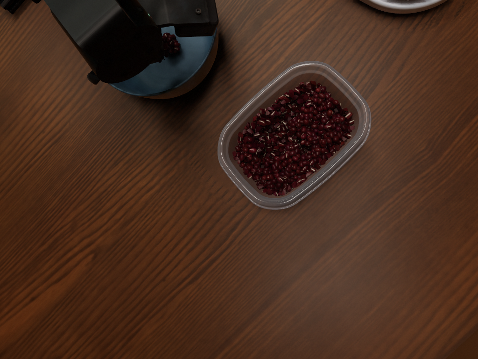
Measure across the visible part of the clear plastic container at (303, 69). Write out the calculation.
Physical size ≈ 16.0 cm
Edge pixels: (237, 186), (350, 83)
Size in the image = √((350 - 237)² + (186 - 83)²) = 153 px
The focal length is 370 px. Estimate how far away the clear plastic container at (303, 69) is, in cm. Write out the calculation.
Distance from the camera = focal length · physical size / size in the image = 370 · 16.0 / 153 = 38.7 cm
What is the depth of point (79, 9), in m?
0.233
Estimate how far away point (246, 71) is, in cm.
48.8
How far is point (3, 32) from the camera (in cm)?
57.1
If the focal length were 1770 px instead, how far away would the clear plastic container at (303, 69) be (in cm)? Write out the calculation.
Distance from the camera = focal length · physical size / size in the image = 1770 · 16.0 / 153 = 185.1 cm
